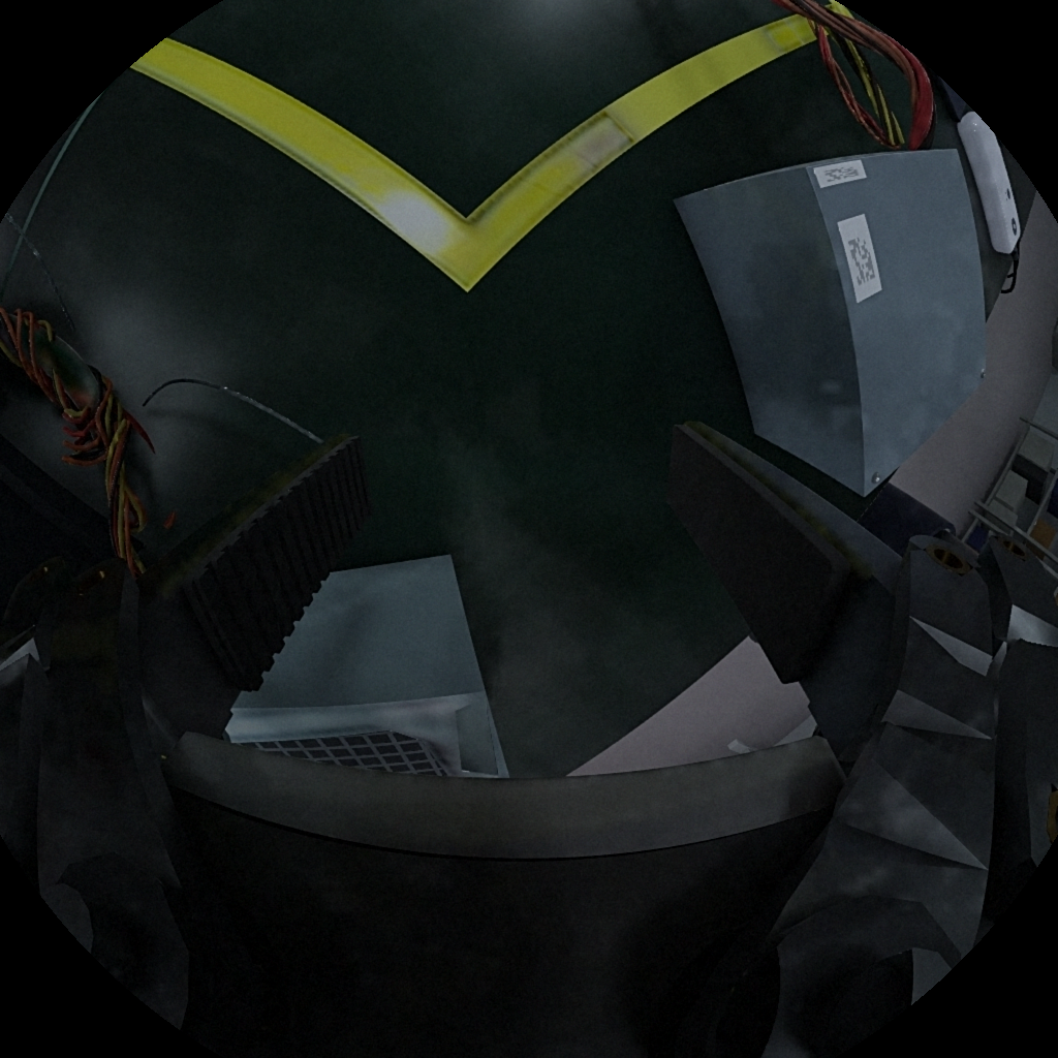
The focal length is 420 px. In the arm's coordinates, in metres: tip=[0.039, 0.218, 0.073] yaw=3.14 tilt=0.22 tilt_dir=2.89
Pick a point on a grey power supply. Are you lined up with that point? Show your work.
Grey power supply: at (856, 343)
Going straight down, the gripper lands at: (483, 390)
Gap right in the picture ~ 0.125 m
Gap up in the picture ~ 0.036 m
Picture right, in the arm's axes = (cos(yaw), sin(yaw)) = (cos(3.14), sin(3.14)) = (-1.000, 0.002)
Picture up, in the arm's axes = (-sin(yaw), cos(yaw)) = (-0.002, -1.000)
Move = gap right * picture right + gap up * picture up = 0.125 * (-1.000, 0.002) + 0.036 * (-0.002, -1.000) = (-0.125, -0.036) m
Goal = tip + move = (0.039, 0.218) + (-0.125, -0.036) = (-0.086, 0.182) m
Distance to move = sqrt((-0.125)**2 + (-0.036)**2) = 0.130 m
Lined up (within 0.02 m)? 0.130 >= 0.02, so no
